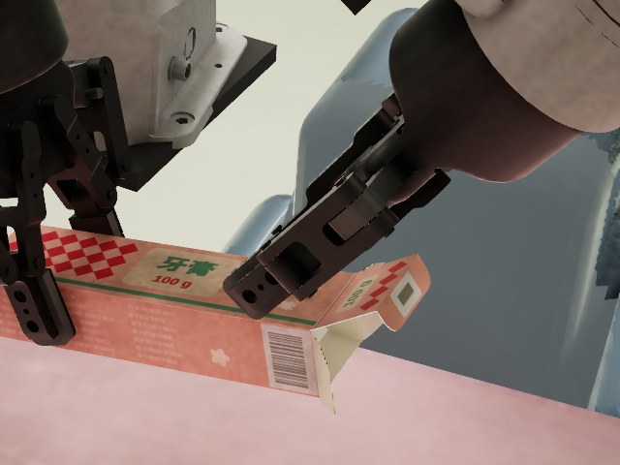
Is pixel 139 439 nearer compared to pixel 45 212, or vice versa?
pixel 45 212

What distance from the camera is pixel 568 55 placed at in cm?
55.5

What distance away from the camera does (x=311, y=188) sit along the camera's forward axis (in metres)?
0.639

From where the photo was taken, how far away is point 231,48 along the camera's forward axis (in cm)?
119.1

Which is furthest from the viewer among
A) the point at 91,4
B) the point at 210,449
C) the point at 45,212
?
the point at 91,4

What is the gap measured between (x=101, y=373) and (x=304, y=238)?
0.325 metres

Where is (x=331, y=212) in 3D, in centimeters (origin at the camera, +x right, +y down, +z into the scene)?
(0.8, -0.7, 60.1)

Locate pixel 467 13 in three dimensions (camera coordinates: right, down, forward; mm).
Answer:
(55, -76, 573)

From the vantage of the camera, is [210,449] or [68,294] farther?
[210,449]

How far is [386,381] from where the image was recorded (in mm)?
918

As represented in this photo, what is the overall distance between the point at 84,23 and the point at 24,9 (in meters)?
0.338

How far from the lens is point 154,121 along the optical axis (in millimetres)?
1080

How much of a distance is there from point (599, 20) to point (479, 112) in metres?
0.063

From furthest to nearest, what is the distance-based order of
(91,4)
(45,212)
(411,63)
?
(91,4) > (45,212) > (411,63)

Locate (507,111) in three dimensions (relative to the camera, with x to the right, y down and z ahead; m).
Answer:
(0.070, -0.043, 0.585)

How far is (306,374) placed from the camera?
710mm

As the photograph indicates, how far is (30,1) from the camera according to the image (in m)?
0.698

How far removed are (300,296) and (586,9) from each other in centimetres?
16.0

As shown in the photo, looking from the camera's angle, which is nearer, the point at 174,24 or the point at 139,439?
the point at 139,439

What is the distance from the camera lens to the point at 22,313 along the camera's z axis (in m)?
0.747

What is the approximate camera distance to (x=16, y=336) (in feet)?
2.554

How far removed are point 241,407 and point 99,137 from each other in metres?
0.256

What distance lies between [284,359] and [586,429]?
0.250m
